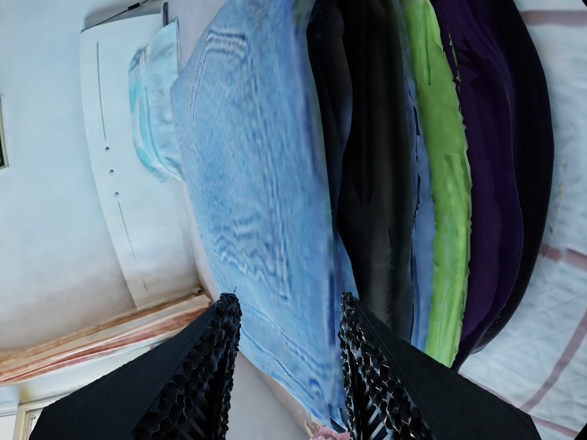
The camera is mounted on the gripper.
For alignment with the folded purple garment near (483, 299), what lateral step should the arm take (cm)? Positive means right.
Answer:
12
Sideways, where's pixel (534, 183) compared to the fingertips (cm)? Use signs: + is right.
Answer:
15
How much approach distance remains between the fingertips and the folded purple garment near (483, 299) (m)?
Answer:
0.02
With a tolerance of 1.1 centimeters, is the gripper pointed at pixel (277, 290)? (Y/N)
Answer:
N
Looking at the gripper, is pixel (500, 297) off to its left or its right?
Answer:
right
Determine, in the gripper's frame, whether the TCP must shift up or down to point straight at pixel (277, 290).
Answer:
down
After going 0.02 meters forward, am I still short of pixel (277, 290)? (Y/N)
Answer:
Y
